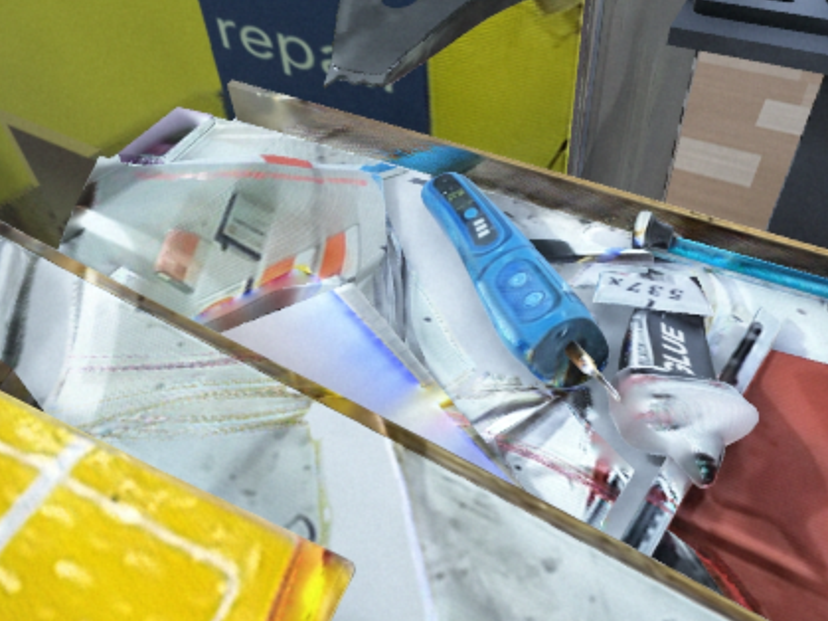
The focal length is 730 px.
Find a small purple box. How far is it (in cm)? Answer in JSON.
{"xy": [166, 133], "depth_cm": 41.8}
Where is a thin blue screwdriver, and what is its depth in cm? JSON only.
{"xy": [698, 252], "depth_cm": 31.5}
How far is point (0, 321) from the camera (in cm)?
25.5
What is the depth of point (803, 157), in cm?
45.9
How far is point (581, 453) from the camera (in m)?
0.253
